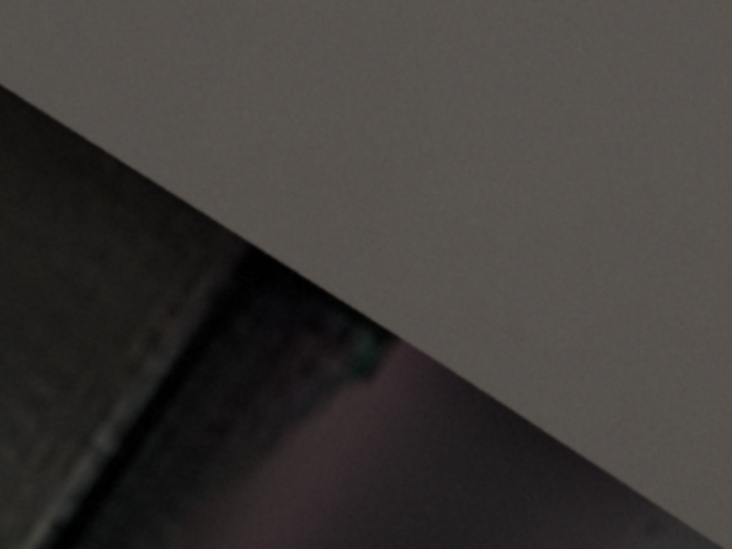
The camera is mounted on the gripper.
Estimate the camera's range to the surface at (702,109).
A) 0.07 m B) 0.02 m C) 0.03 m D) 0.14 m
D
What is the depth value of the surface at (535,377)?
A) 0.23 m B) 0.14 m C) 0.61 m D) 0.38 m
B
Could you estimate how far the surface at (674,494) is from the camera?
A) 0.14 m B) 0.01 m C) 0.03 m D) 0.07 m
A
What distance is the surface at (400,32) from the camera at?
A) 0.55 m B) 1.10 m C) 0.14 m D) 0.28 m
C
How far do you reckon the surface at (603,82) is from the surface at (702,109), in m?
0.01 m.
Please tell me the depth of the surface at (416,54) as seen from the camera.
A) 0.14 m B) 0.20 m
A
If you measured straight from the surface at (674,494) to the surface at (416,54) with a ruler, what would you get?
A) 0.02 m B) 0.04 m C) 0.09 m D) 0.01 m
B
Give me the range from the camera to the surface at (379,25).
A) 0.14 m B) 0.27 m C) 0.52 m D) 0.07 m
A
